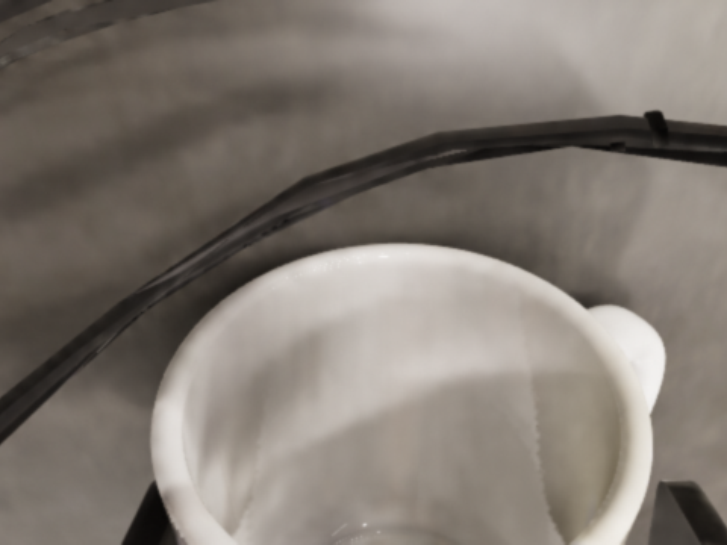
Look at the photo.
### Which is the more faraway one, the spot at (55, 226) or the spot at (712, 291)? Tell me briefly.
The spot at (712, 291), I'd say.

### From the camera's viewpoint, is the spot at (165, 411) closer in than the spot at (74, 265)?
yes

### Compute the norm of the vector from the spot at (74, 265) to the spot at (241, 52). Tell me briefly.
roughly 5.3cm

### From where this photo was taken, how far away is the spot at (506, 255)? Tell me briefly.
Roughly 15.0cm from the viewpoint.

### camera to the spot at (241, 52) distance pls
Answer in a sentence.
I'd estimate 11.9cm.

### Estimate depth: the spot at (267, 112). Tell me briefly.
12.6cm from the camera.

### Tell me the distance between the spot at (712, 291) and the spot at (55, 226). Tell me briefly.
Estimated: 13.7cm.

